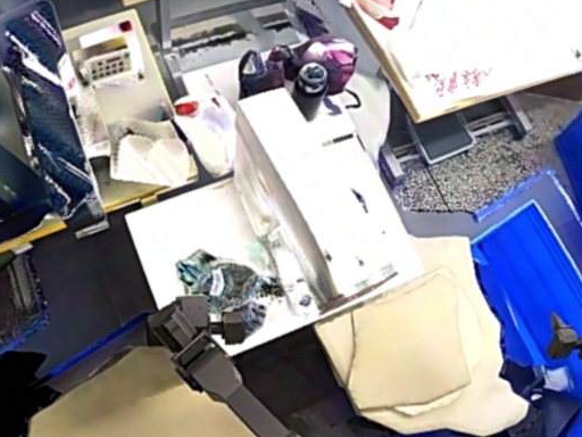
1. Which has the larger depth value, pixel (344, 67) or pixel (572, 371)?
Pixel (572, 371).
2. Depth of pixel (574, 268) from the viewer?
1.66 meters.
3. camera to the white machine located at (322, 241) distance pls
0.77 meters.
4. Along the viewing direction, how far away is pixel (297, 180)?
0.82 meters.
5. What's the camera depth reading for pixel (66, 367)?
1.30 meters.
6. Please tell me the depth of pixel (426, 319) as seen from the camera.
1.37 meters.
